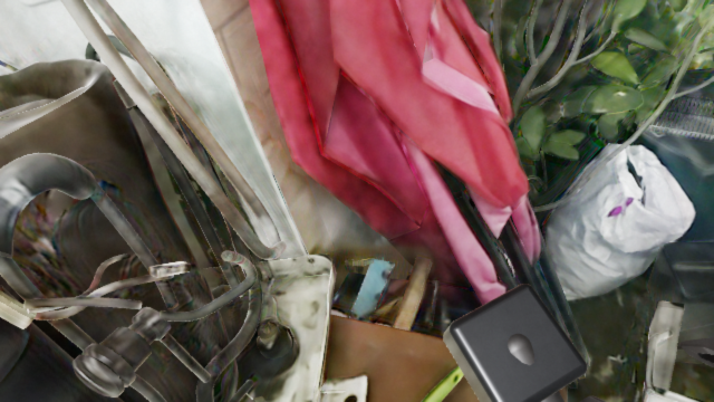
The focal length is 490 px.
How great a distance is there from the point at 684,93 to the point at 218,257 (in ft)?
3.215

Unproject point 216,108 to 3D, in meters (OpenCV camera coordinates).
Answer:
(-0.111, -0.073, 0.384)

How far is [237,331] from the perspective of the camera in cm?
42.1

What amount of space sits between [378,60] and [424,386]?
1.421 ft

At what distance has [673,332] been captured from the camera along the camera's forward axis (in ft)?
2.988

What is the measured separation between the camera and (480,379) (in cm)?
19.0

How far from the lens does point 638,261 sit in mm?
1337

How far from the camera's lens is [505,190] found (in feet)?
2.610

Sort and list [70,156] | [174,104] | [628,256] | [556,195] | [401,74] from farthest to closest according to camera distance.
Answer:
1. [556,195]
2. [628,256]
3. [401,74]
4. [174,104]
5. [70,156]

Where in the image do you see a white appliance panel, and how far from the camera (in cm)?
(667, 344), 92.7 cm

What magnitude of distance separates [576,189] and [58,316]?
1004 millimetres

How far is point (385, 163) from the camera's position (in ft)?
2.554

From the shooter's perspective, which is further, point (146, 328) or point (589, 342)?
point (589, 342)

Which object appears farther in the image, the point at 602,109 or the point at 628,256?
the point at 628,256

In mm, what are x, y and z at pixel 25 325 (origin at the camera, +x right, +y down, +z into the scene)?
(-132, 50, 193)

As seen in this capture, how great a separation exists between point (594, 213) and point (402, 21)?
84.7 centimetres

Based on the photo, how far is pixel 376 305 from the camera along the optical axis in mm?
965

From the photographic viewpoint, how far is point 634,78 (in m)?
1.045
